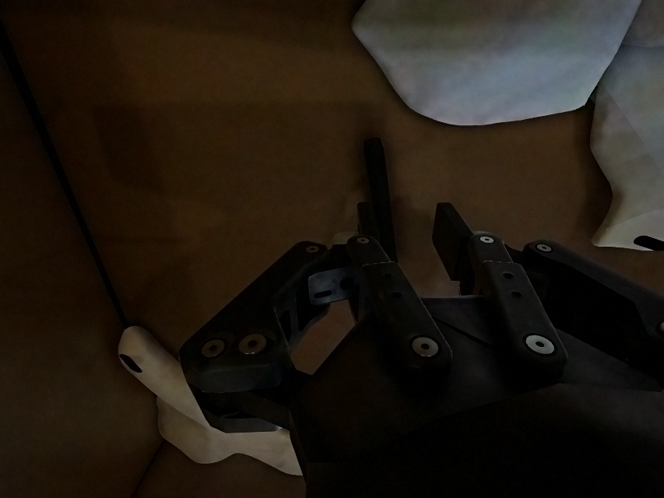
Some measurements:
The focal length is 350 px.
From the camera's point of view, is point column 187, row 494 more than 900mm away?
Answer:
no
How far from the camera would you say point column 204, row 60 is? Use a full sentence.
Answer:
Point column 204, row 60 has a depth from the camera of 165mm.
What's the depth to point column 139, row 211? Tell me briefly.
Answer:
Measured from the camera, point column 139, row 211 is 222mm away.
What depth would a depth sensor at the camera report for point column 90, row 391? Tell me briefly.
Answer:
The camera is separated from point column 90, row 391 by 283mm.
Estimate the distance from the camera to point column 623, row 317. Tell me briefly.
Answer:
The depth of point column 623, row 317 is 95mm.
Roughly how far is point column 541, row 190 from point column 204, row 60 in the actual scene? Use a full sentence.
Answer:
Point column 204, row 60 lies at a distance from point column 541, row 190 of about 187mm.
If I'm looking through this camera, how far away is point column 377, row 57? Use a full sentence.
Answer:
By my estimate, point column 377, row 57 is 157mm from the camera.
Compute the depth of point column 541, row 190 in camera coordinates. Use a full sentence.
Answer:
From the viewpoint of this photo, point column 541, row 190 is 191mm away.
